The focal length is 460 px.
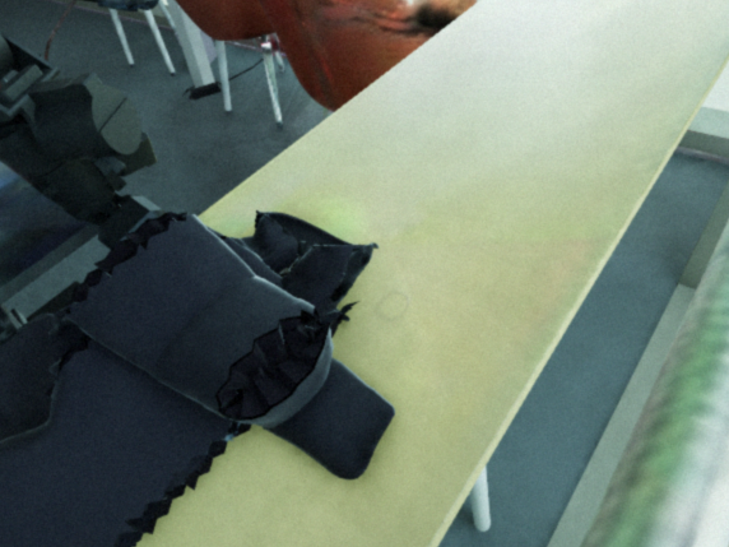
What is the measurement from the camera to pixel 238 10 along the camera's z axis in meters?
1.72

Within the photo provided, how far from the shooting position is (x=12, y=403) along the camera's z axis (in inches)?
17.13

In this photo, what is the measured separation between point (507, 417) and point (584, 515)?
716mm

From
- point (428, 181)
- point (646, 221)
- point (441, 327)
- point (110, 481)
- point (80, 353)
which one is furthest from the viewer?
point (646, 221)

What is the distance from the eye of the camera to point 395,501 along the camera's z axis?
33.9 cm

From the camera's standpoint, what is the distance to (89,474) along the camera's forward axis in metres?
0.34

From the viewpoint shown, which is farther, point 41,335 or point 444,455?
point 41,335

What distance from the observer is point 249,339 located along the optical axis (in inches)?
12.82

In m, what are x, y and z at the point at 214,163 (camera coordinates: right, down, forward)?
(-0.641, -0.470, 2.021)

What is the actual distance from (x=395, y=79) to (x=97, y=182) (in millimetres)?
485

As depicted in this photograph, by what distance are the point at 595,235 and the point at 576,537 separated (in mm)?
700

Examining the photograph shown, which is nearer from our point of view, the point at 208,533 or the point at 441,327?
the point at 208,533

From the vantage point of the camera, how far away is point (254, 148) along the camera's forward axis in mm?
2046

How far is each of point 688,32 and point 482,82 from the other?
326 millimetres

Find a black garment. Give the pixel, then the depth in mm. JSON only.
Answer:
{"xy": [217, 319], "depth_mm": 351}

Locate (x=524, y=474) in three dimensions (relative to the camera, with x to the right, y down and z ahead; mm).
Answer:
(341, 428, 976)

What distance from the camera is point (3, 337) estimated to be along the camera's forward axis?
0.52 m

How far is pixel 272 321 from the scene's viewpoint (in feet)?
1.10
